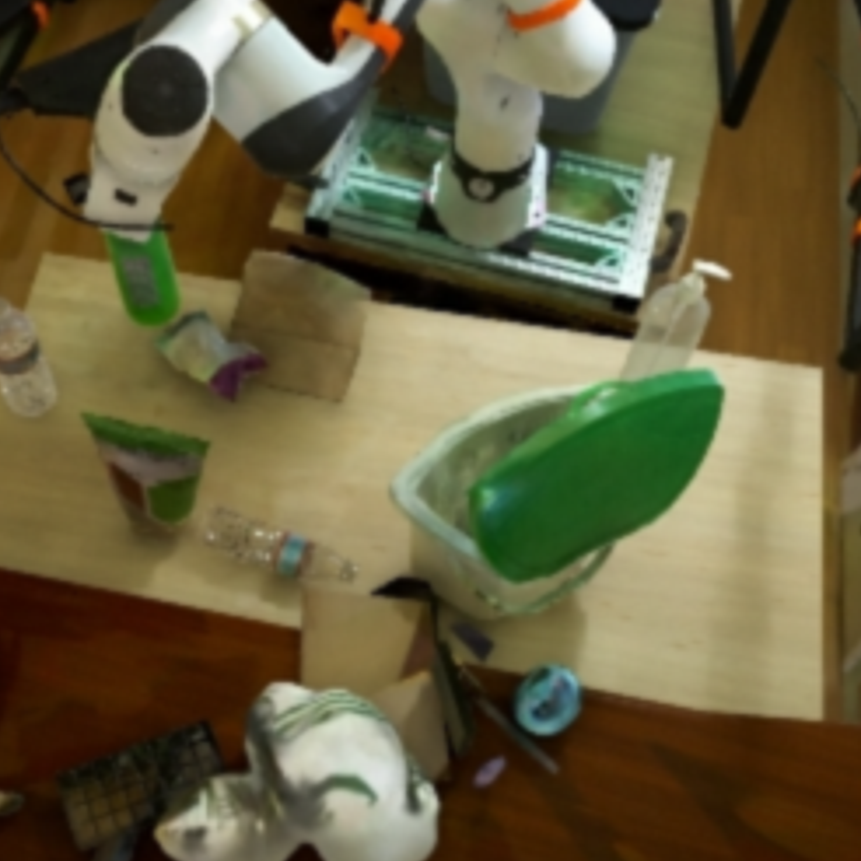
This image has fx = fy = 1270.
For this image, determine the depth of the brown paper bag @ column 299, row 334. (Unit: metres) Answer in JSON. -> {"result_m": 1.67}
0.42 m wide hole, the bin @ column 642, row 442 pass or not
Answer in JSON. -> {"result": true}
